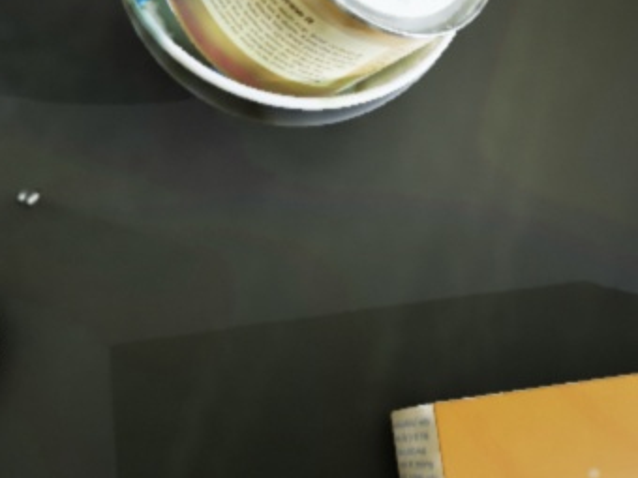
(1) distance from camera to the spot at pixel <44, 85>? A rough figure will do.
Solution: Around 0.32 meters.
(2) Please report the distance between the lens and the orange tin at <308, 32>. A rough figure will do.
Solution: Around 0.25 meters.
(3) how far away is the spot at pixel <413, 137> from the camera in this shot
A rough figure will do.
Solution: Around 0.34 meters.
